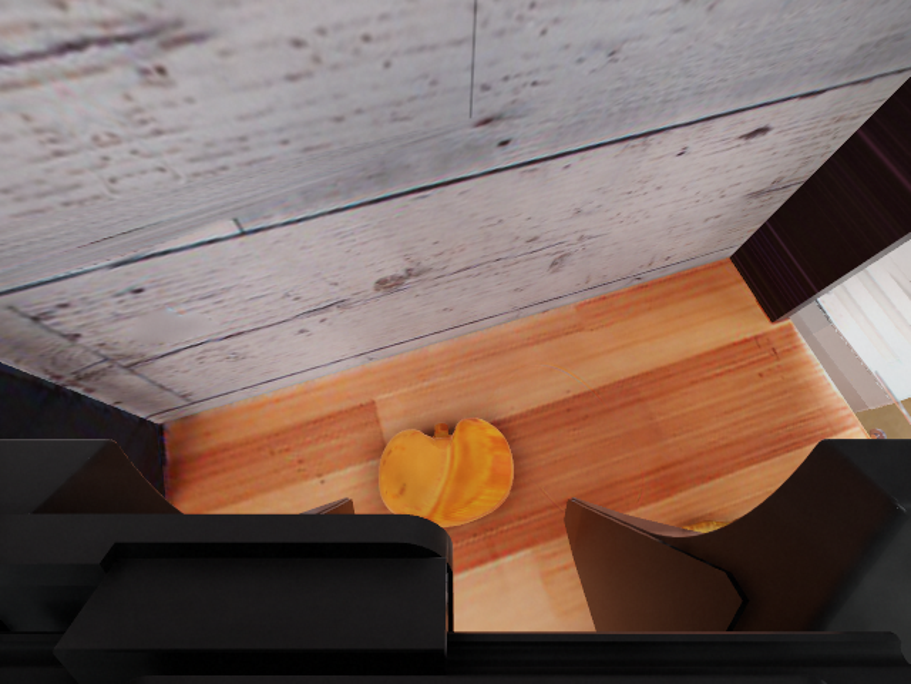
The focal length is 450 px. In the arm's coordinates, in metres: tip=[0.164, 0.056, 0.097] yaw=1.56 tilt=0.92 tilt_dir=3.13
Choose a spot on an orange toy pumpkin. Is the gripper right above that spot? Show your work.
Orange toy pumpkin: pixel (427, 478)
Where the gripper would land: (458, 512)
Offset right in the picture ≈ -0.014 m
Offset up in the picture ≈ 0.014 m
Picture right, in the arm's axes = (cos(yaw), sin(yaw)) = (cos(1.56), sin(1.56)) = (0.011, 1.000)
Picture up, in the arm's axes = (-sin(yaw), cos(yaw)) = (-1.000, 0.011)
Move = offset right × picture right + offset up × picture up = -0.014 × (0.011, 1.000) + 0.014 × (-1.000, 0.011) = (-0.014, -0.014) m
Target = tip + move = (0.164, 0.056) + (-0.014, -0.014) = (0.150, 0.042) m
Distance to move = √((-0.014)² + (-0.014)²) = 0.01980 m
Lined up (within 0.02 m)? 0.01980 < 0.02, so yes
